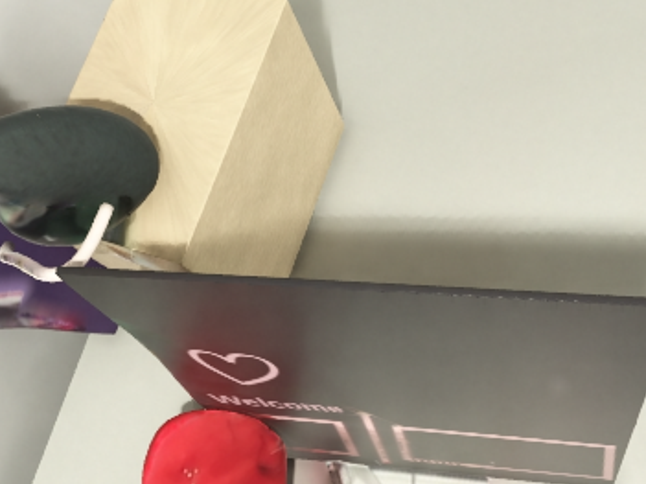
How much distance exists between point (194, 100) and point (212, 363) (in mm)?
123

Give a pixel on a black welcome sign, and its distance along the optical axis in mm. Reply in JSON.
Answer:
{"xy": [558, 424], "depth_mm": 411}

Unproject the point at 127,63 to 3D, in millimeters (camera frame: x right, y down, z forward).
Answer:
(-94, -86, 450)

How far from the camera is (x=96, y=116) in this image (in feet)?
1.28

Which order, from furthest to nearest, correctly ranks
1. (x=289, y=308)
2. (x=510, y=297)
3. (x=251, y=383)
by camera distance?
1. (x=251, y=383)
2. (x=289, y=308)
3. (x=510, y=297)

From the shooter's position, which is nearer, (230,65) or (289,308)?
(289,308)

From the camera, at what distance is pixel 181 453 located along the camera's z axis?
46.3 cm

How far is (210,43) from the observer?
0.44 metres

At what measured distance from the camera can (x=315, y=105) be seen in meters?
0.52

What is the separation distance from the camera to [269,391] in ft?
1.40

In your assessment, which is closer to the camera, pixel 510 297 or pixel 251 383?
pixel 510 297

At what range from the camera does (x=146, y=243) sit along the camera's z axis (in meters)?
0.42

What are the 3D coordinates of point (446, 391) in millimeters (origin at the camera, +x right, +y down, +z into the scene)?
(51, 62, 393)

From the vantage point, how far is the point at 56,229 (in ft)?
1.30

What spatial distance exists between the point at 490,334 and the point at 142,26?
0.24m

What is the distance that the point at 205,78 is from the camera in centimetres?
43.9

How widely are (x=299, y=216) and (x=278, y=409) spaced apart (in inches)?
5.42

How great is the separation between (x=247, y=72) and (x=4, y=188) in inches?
5.05
